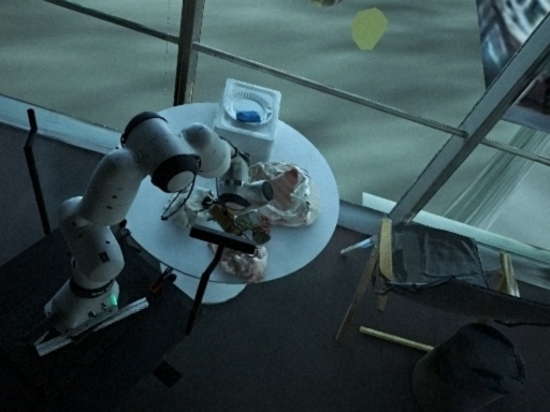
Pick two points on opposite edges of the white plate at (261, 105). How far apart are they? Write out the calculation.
True span ≈ 22.4 cm
Opposite edges: (226, 97), (270, 119)
Span in the image = √((270 − 226)² + (119 − 97)²) = 49 px
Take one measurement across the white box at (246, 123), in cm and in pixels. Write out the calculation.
True span ≈ 27.1 cm
Opposite edges: (216, 115), (276, 131)
Span in the image = √((276 − 216)² + (131 − 115)²) = 62 px
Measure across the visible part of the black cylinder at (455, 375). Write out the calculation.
True span ≈ 57.3 cm
Opposite edges: (415, 396), (515, 346)
Span in the image = √((515 − 415)² + (396 − 346)²) = 112 px
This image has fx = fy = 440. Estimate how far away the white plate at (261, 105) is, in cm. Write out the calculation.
Depth = focal length × true span / span in the image = 440 × 22.4 / 49 = 201.1 cm
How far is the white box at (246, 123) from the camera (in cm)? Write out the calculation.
Depth = focal length × true span / span in the image = 440 × 27.1 / 62 = 192.3 cm
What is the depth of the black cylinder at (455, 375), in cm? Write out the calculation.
Depth = focal length × true span / span in the image = 440 × 57.3 / 112 = 225.1 cm
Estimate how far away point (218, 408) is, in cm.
206.2
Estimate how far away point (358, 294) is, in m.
2.30
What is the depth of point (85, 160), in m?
2.71
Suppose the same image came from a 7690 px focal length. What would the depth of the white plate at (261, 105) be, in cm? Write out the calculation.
Depth = focal length × true span / span in the image = 7690 × 22.4 / 49 = 3515.4 cm
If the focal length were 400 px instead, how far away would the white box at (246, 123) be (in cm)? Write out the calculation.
Depth = focal length × true span / span in the image = 400 × 27.1 / 62 = 174.8 cm
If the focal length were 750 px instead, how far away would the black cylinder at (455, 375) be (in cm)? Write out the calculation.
Depth = focal length × true span / span in the image = 750 × 57.3 / 112 = 383.7 cm
